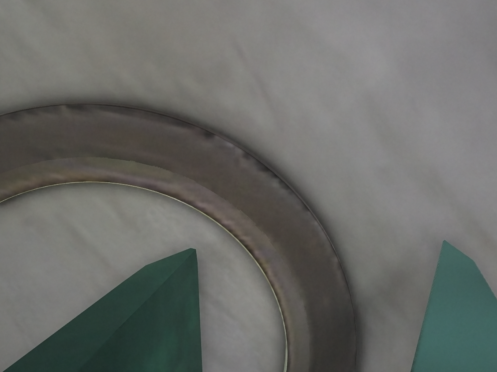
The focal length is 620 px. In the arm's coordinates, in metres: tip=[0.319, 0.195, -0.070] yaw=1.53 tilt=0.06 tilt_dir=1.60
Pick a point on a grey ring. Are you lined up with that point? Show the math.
Grey ring: at (250, 201)
Spot straight below the gripper: (291, 292)
Gap right in the picture ≈ -0.009 m
Gap up in the picture ≈ 0.020 m
Picture right, in the arm's axes = (cos(yaw), sin(yaw)) = (cos(1.53), sin(1.53)) = (0.041, 0.999)
Picture up, in the arm's axes = (-sin(yaw), cos(yaw)) = (-0.999, 0.041)
Move = gap right × picture right + gap up × picture up = -0.009 × (0.041, 0.999) + 0.020 × (-0.999, 0.041) = (-0.020, -0.008) m
Target = tip + move = (0.319, 0.195) + (-0.020, -0.008) = (0.299, 0.187) m
Distance to move = √((-0.020)² + (-0.008)²) = 0.022 m
Lined up (within 0.02 m)? 0.022 ≥ 0.02, so no
